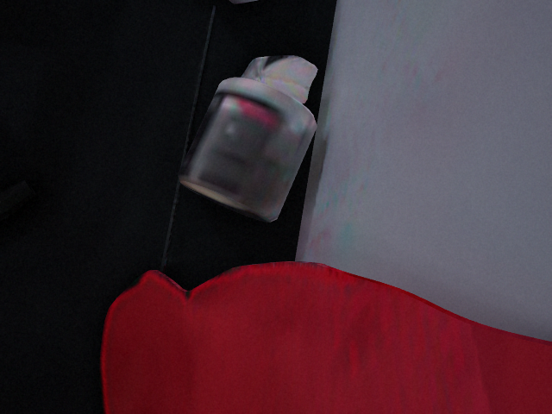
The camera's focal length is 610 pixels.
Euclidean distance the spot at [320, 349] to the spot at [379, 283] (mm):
37
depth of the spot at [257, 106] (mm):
343
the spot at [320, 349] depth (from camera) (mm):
216
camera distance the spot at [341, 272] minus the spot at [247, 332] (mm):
-80
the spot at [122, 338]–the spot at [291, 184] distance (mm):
140
